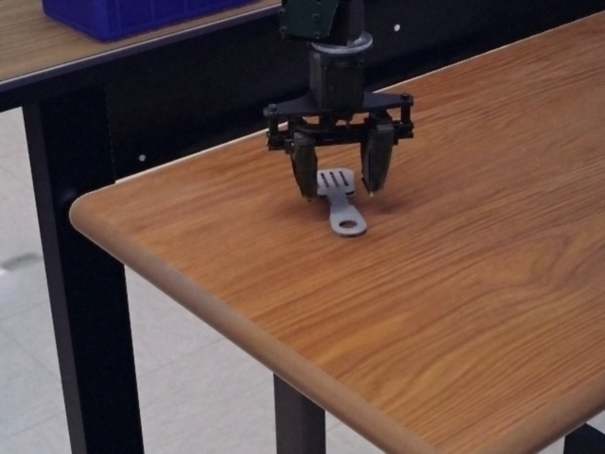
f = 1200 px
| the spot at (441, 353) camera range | 68 cm |
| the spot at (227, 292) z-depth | 75 cm |
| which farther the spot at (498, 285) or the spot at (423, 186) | the spot at (423, 186) |
